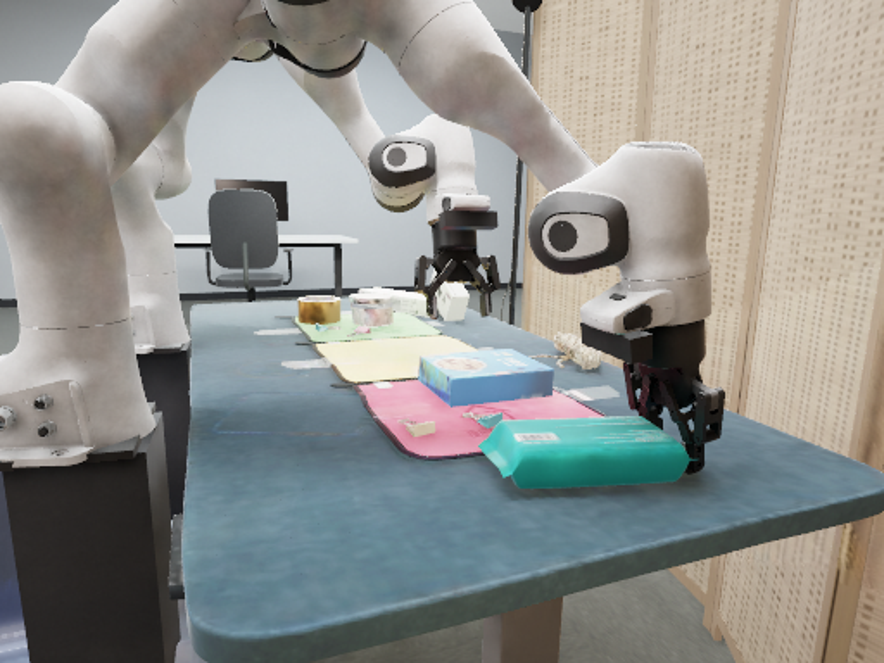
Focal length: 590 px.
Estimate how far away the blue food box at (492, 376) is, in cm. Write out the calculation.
True span ≈ 20.3 cm
Endpoints: (421, 382), (553, 371)
Apparent span = sqrt((553 - 421)^2 + (382 - 371)^2) = 132 px
Depth = focal length * true span / apparent span = 590 * 20.3 / 132 = 90.7 cm
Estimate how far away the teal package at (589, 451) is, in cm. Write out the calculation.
True span ≈ 20.3 cm
Endpoints: (485, 455), (685, 449)
Apparent span = sqrt((685 - 485)^2 + (455 - 449)^2) = 200 px
Depth = focal length * true span / apparent span = 590 * 20.3 / 200 = 59.9 cm
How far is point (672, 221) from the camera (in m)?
0.562
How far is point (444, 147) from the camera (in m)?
0.963
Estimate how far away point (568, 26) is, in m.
1.853
